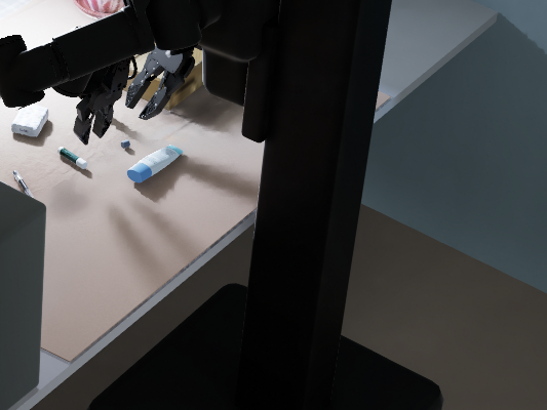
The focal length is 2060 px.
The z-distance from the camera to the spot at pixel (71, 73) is 368 centimeters.
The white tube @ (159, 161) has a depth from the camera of 424 centimeters.
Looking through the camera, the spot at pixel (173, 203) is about 418 centimeters away.
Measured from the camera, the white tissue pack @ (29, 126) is 430 centimeters away.
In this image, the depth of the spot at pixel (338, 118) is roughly 385 centimeters.
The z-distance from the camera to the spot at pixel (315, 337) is 421 centimeters.
